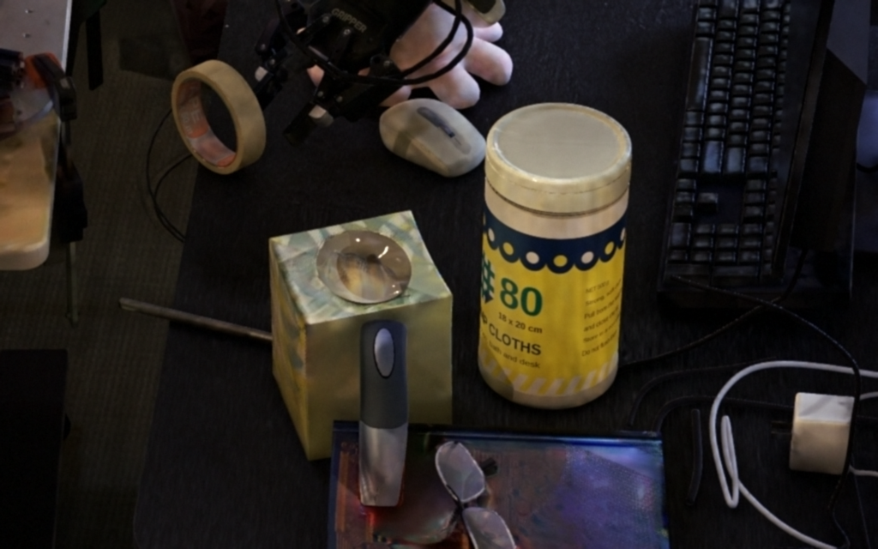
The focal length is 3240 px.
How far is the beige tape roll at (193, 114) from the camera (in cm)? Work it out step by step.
True size ≈ 9.2 cm
Edge pixels: (193, 67), (243, 167)
Size in the image = √((243 - 193)² + (167 - 67)²) = 112 px
Depth = focal length × true size / size in the image = 3240 × 9.2 / 112 = 266.1 cm
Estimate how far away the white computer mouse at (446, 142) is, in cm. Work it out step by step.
True size ≈ 9.3 cm
Edge pixels: (385, 111), (482, 160)
Size in the image = √((482 - 385)² + (160 - 111)²) = 109 px
Depth = focal length × true size / size in the image = 3240 × 9.3 / 109 = 276.4 cm
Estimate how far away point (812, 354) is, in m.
2.538
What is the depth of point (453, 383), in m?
2.495
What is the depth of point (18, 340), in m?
3.697
